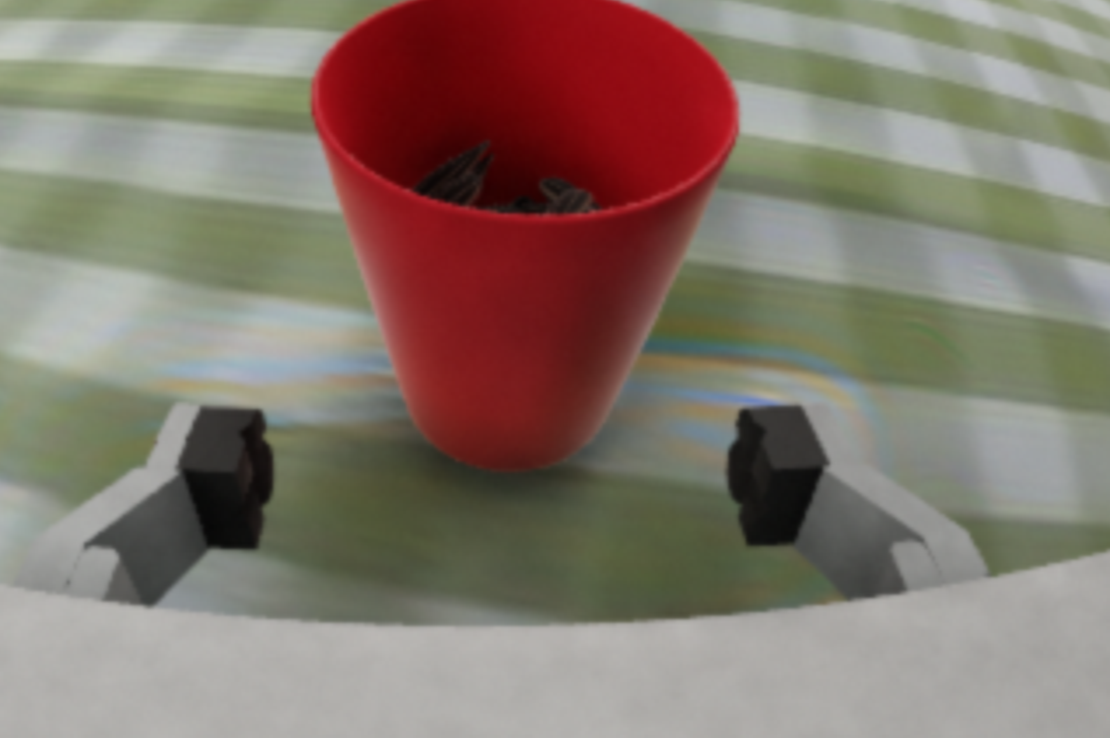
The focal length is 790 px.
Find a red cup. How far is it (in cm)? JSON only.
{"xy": [537, 75], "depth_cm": 15.3}
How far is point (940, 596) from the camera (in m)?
0.076
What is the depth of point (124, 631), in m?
0.073
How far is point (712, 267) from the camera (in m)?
0.206
